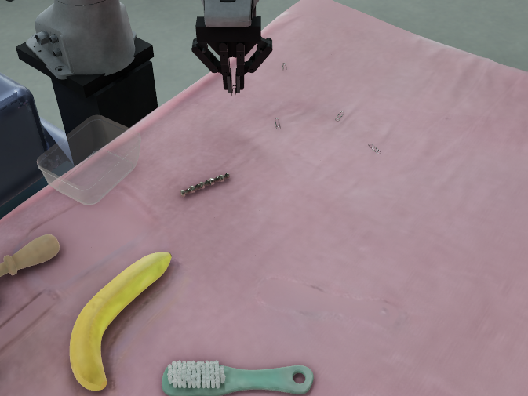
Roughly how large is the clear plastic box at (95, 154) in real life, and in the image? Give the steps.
Physical size ≈ 14.1 cm
Opposite edges: (56, 190), (126, 127)
Size in pixels = √((126 − 56)² + (190 − 127)²) = 94 px
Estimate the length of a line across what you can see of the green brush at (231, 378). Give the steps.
Physical size ≈ 17.2 cm
Opposite edges: (162, 378), (313, 378)
Size in pixels = 313 − 162 = 151 px
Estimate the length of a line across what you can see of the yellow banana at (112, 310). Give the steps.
Physical size ≈ 16.0 cm
Opposite edges: (76, 380), (140, 258)
Size in pixels = √((140 − 76)² + (380 − 258)²) = 138 px
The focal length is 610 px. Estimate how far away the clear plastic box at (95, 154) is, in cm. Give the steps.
Depth = focal length × physical size ÷ size in pixels = 610 × 14.1 ÷ 94 = 91.5 cm
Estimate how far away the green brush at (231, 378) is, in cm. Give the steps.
Depth = focal length × physical size ÷ size in pixels = 610 × 17.2 ÷ 151 = 69.5 cm
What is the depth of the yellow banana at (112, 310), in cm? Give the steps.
Depth = focal length × physical size ÷ size in pixels = 610 × 16.0 ÷ 138 = 70.7 cm
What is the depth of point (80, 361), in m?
0.686
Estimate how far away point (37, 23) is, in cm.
115.4
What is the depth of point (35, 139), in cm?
113.2
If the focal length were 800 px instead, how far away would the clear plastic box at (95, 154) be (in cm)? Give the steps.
Depth = focal length × physical size ÷ size in pixels = 800 × 14.1 ÷ 94 = 120.0 cm
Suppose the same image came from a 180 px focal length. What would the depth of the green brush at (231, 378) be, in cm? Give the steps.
Depth = focal length × physical size ÷ size in pixels = 180 × 17.2 ÷ 151 = 20.5 cm
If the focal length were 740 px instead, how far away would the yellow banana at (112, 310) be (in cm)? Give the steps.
Depth = focal length × physical size ÷ size in pixels = 740 × 16.0 ÷ 138 = 85.8 cm
